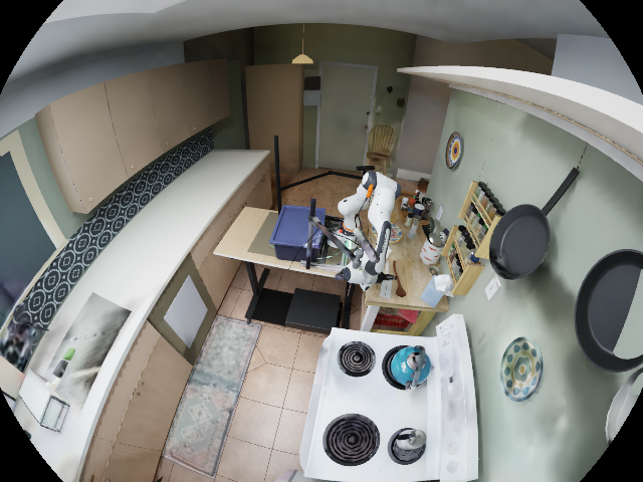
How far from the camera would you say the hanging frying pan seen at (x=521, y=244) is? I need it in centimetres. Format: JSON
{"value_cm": 65.2}
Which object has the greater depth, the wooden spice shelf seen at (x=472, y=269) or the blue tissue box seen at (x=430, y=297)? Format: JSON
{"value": "blue tissue box"}
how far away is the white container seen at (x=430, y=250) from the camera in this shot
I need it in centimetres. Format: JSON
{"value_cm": 151.1}
